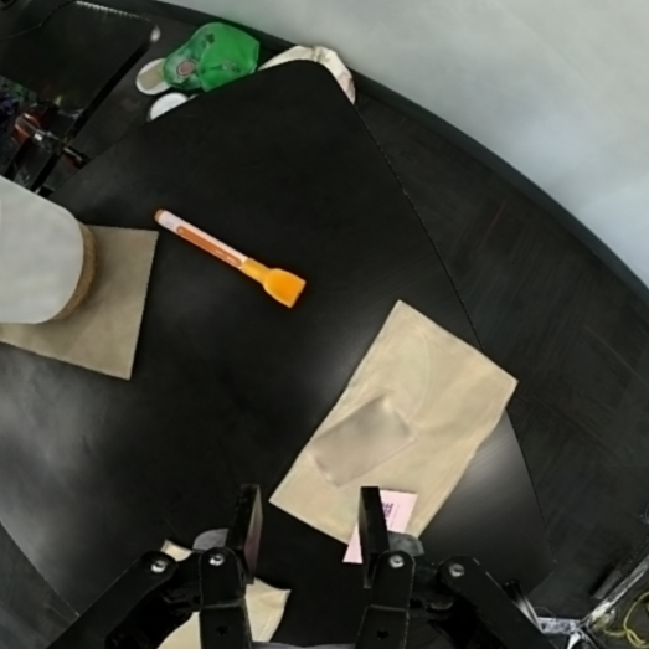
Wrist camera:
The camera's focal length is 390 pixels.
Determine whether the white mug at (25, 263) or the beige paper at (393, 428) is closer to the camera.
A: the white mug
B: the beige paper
A

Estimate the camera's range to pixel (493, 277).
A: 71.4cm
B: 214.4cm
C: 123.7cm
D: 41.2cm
C

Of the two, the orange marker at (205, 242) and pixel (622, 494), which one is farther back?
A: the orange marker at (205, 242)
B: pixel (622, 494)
B

